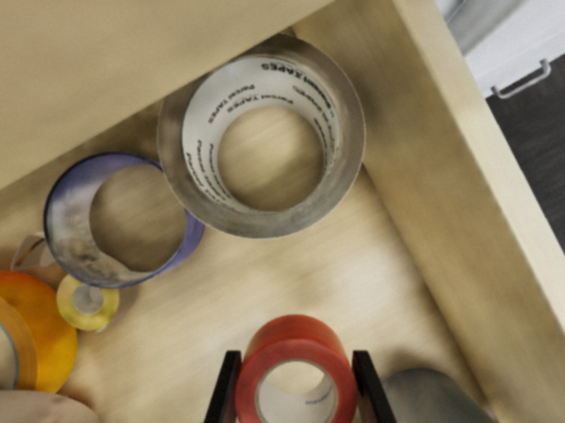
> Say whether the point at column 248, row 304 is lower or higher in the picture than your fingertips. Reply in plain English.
The point at column 248, row 304 is higher in the picture.
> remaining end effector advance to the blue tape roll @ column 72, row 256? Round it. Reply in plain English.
Looking down the gripper's axis, the fingertips are behind the blue tape roll @ column 72, row 256 by 3 centimeters.
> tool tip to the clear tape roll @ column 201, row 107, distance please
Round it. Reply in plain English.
The gap from the gripper tips to the clear tape roll @ column 201, row 107 is around 14 centimeters.
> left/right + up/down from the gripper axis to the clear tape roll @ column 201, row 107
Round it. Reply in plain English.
To line the gripper up with the clear tape roll @ column 201, row 107 in its own frame, it should move 5 centimeters to the left and 13 centimeters up.
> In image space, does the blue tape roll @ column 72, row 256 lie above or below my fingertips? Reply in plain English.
In the picture, the blue tape roll @ column 72, row 256 is above the fingertips.
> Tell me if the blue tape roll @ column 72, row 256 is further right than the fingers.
No
